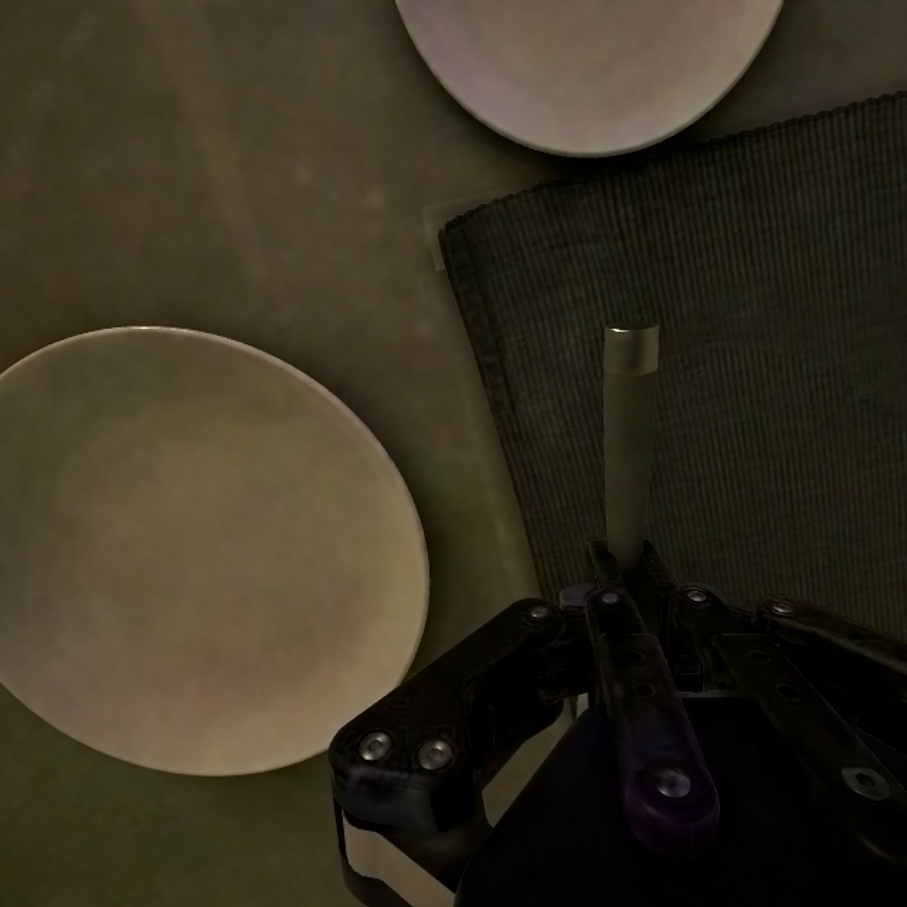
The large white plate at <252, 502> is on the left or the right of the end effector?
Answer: Left
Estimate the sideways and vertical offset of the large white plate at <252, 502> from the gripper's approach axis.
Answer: Left: 14.7 cm, then up: 1.0 cm
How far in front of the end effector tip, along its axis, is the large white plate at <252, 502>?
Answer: 4.2 cm
